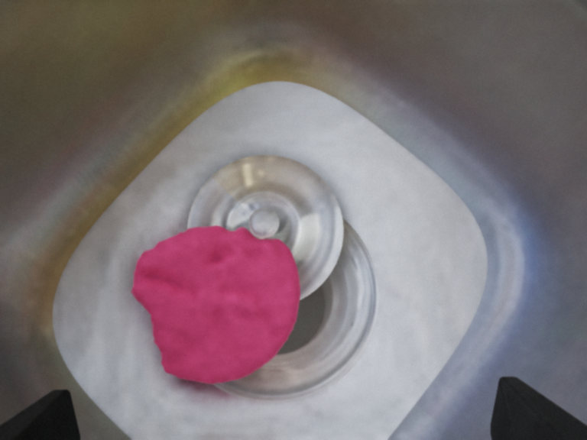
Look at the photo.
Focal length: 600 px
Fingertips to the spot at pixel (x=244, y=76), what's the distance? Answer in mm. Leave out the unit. 264
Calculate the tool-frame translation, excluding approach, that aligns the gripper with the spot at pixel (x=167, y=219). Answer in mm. left 71; down 68
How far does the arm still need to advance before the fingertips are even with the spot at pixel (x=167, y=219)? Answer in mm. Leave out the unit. 213
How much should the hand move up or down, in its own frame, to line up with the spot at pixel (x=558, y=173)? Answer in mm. down 24
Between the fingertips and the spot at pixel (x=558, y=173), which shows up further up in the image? The spot at pixel (x=558, y=173)
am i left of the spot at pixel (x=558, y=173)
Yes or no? Yes
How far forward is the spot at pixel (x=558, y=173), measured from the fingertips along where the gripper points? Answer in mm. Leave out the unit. 176
